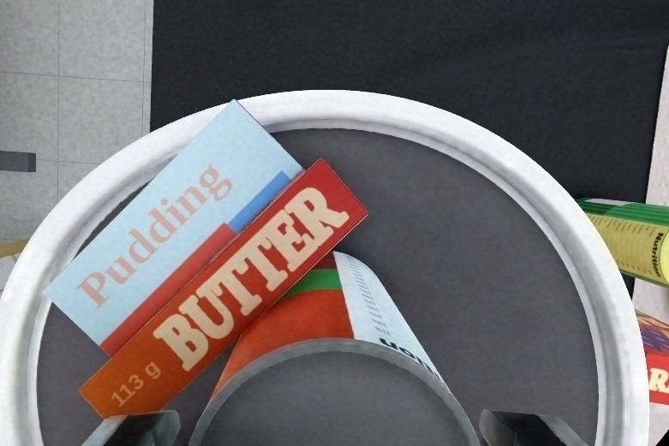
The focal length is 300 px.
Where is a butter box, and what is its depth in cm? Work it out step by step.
Pixel: (231, 304)
Edges: (101, 416), (345, 185)
Size in pixels = √((345 - 101)² + (416 - 185)²) = 336 px
True size ≈ 10.0 cm
Distance = focal length · true size / size in pixels = 300 · 10.0 / 336 = 8.9 cm
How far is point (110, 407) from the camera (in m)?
0.09
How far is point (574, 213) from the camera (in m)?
0.13
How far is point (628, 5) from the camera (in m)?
0.30
